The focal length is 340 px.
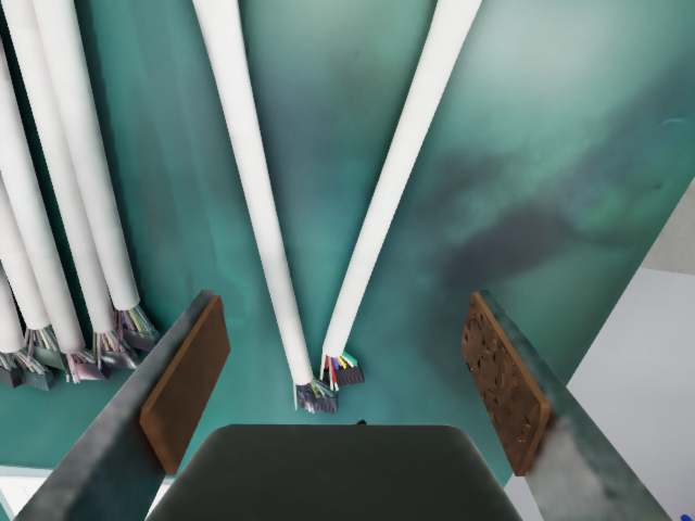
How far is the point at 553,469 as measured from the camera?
74 millimetres

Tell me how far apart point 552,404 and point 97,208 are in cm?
18.6

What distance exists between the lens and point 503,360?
9.3cm

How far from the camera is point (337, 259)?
0.604 ft

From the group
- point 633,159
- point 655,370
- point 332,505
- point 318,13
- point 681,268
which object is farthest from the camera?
point 655,370

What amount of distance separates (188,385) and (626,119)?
200 millimetres

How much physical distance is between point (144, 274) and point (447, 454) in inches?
7.95

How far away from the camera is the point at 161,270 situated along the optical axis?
0.616 ft

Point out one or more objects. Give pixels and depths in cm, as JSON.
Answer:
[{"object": "white cable", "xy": [446, 40], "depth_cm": 12.9}, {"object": "cable harness", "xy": [96, 176], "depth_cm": 15.0}]

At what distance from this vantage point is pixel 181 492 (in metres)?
0.022

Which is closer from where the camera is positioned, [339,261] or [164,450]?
[164,450]

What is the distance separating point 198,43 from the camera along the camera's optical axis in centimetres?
13.9

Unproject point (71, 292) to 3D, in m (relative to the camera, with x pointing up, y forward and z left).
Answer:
(-0.018, 0.195, 0.156)

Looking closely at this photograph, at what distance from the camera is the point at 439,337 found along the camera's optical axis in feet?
0.682

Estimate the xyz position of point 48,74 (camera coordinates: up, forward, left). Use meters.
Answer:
(0.074, 0.137, 0.119)

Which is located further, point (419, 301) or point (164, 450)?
point (419, 301)

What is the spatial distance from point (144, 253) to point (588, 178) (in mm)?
225

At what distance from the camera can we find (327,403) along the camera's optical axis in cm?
21.7
